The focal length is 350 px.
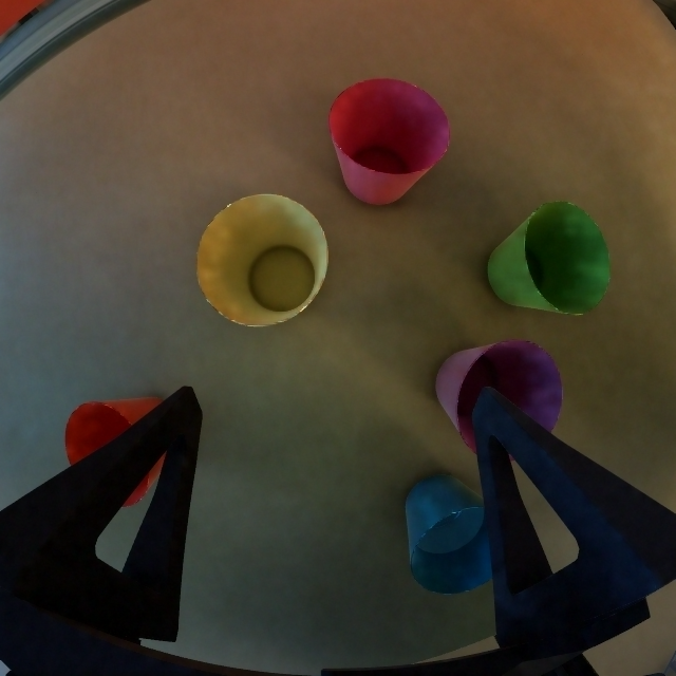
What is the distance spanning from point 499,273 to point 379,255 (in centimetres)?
9.3

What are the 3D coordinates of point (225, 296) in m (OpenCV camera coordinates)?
(-0.070, -0.026, 0.209)

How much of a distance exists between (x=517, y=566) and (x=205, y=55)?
0.445m

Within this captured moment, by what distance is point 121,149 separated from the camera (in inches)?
10.33

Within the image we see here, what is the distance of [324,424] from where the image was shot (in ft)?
0.883

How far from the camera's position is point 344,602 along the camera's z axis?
0.274m

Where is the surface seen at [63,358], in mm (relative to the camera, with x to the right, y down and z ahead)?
(-268, 20, 267)

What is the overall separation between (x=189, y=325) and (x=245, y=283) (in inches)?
2.41

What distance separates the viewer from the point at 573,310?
7.75 inches

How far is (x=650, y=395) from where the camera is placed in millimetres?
271

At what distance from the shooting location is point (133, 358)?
26.7 cm

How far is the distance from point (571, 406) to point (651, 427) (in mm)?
140

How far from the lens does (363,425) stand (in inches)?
10.61

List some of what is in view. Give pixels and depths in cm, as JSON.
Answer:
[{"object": "green plastic cup", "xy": [570, 282], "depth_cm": 22.4}, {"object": "yellow plastic cup", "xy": [284, 256], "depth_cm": 26.3}, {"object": "pink plastic cup", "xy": [388, 161], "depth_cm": 26.1}]

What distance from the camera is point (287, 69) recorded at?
26.1cm
